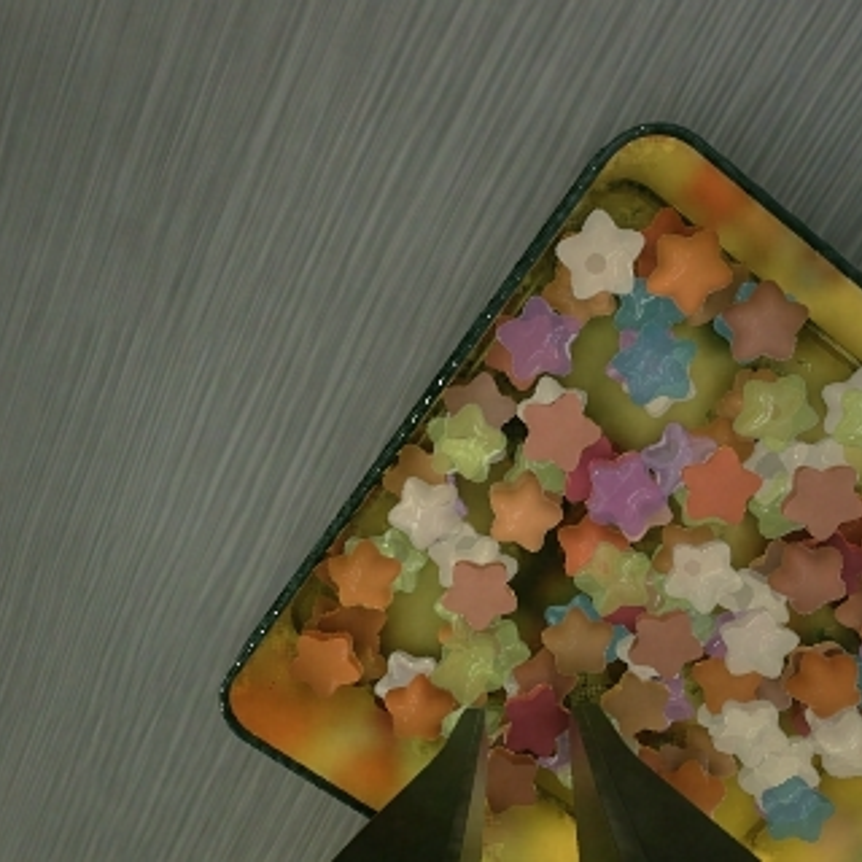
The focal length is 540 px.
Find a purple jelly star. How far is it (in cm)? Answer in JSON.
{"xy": [534, 332], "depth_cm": 13.0}
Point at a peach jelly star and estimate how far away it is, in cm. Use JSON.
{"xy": [572, 634], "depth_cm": 14.8}
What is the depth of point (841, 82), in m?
0.14
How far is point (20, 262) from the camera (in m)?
0.15
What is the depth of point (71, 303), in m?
0.15
